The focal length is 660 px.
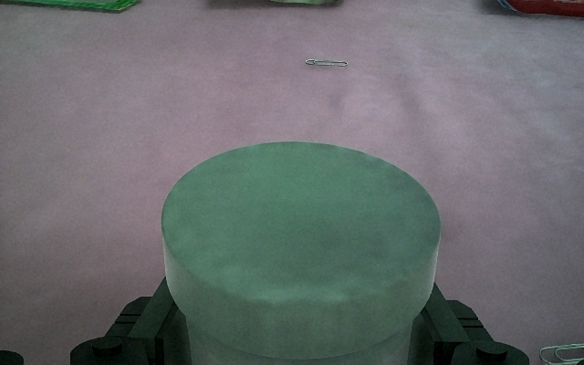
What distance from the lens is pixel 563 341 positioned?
0.701 feet

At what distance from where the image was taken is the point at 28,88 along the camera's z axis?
0.391 m

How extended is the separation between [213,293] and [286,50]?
13.99 inches

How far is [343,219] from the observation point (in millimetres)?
127

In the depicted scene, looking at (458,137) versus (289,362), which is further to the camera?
(458,137)

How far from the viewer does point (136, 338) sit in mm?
119

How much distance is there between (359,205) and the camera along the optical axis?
131 mm

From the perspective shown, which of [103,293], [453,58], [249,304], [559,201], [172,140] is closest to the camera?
[249,304]

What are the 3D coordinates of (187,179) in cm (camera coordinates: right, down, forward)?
(-2.2, -0.1, 13.8)

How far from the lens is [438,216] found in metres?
0.128

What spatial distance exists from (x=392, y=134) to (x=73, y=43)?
0.246 metres

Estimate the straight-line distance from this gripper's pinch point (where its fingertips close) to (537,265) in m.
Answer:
0.132

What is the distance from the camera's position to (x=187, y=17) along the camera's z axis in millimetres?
513

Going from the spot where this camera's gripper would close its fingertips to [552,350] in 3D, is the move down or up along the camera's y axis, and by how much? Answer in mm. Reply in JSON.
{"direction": "down", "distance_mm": 21}

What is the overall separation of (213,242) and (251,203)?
0.014 m

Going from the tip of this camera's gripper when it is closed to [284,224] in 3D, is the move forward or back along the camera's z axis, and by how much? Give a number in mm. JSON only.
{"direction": "back", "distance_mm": 27}

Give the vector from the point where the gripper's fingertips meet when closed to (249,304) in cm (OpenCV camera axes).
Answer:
(-0.8, -1.3, -4.4)

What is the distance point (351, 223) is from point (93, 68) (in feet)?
1.093

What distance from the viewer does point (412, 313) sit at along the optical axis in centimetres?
12.0

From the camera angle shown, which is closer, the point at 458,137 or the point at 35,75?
the point at 458,137

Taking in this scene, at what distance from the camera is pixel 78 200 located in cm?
28.6

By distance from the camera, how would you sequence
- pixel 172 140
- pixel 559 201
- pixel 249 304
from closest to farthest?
pixel 249 304, pixel 559 201, pixel 172 140

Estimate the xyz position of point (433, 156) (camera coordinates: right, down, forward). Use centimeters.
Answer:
(6.8, -1.3, 32.1)

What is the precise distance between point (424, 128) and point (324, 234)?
0.237 meters

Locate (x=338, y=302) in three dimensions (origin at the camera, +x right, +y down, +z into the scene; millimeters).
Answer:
(7, 20, 108)

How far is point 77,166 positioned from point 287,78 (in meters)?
0.147

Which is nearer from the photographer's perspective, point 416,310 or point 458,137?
point 416,310
